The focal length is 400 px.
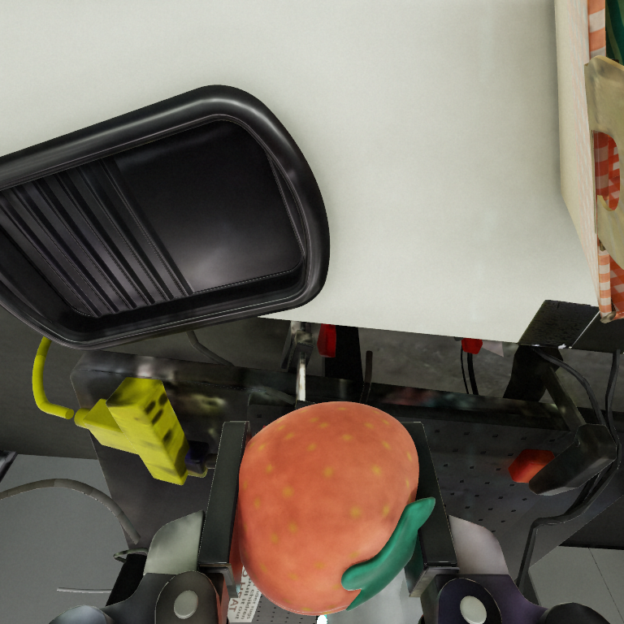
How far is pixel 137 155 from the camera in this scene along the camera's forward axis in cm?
25.4

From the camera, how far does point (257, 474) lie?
3.69 inches

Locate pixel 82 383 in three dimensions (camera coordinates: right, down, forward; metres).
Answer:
(-0.196, 0.061, 0.338)

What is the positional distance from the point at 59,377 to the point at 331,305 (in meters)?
1.632

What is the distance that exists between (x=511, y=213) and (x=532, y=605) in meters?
0.253

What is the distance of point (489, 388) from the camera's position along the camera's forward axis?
1580 millimetres

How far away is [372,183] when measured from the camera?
265 mm

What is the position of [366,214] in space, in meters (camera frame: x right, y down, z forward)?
(0.038, -0.069, 0.279)

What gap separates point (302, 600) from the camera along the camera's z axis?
87 millimetres

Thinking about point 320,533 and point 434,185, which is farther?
point 434,185

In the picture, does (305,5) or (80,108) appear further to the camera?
(80,108)

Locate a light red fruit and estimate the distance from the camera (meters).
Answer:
(355,533), 0.079 meters

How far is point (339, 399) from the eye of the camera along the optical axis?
0.344 metres

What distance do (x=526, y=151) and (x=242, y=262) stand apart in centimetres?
20.6

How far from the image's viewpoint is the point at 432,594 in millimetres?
86

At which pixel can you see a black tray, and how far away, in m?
(105,222), 0.283 m

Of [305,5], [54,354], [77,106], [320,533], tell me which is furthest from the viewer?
[54,354]

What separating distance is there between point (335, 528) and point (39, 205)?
30.1 cm

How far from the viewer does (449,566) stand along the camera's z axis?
0.085 meters
